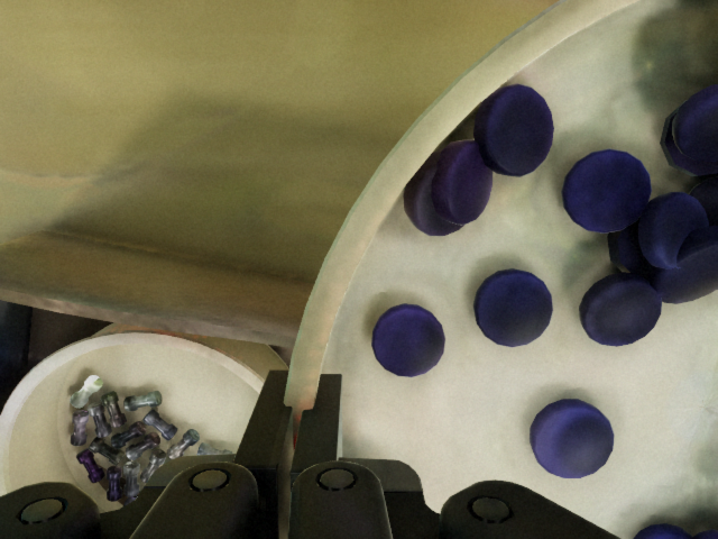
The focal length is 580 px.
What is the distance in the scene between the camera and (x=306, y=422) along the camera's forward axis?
9.6cm

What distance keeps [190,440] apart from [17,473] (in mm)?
66

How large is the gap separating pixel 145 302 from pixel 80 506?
0.130 meters

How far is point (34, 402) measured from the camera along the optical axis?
8.96 inches

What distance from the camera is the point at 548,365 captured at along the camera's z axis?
12.7 cm

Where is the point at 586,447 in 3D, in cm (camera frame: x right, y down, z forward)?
(4.9, 3.8, 12.5)

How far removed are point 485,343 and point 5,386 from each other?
0.691 feet

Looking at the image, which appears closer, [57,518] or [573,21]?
[57,518]

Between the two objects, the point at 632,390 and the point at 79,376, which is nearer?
the point at 632,390

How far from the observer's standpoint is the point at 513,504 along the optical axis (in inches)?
2.75

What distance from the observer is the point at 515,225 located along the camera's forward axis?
12.0 centimetres

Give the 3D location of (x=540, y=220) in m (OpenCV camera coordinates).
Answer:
(0.037, -0.010, 0.120)

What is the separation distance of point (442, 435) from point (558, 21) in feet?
0.283

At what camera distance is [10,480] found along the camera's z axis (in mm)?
225

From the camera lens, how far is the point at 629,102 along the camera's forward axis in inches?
4.54

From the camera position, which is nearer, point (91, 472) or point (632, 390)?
point (632, 390)

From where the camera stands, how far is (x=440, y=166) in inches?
4.03
